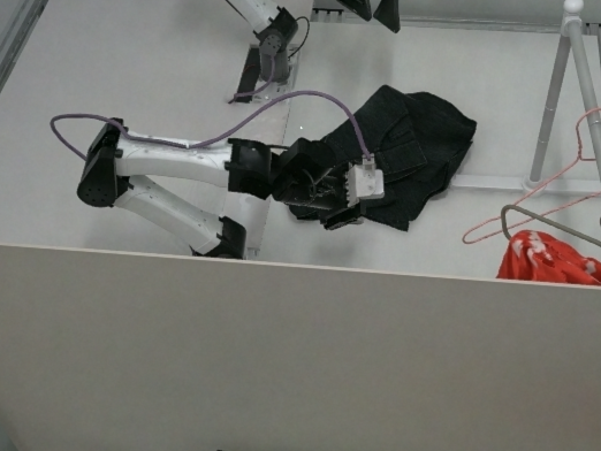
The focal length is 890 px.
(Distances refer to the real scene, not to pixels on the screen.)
Between the spot at x=250, y=177 and the spot at x=144, y=98, the distance is 0.74 m.
The distance between the lens and the spot at x=398, y=198 is 1.82 m.
The spot at x=144, y=98 appears at a camera distance of 2.06 m.
The estimated distance from the spot at x=503, y=209 to the spot at x=440, y=152 is 0.55 m.
Of the spot at x=250, y=177 and the spot at x=440, y=152, the one farther from the camera is the spot at x=440, y=152.
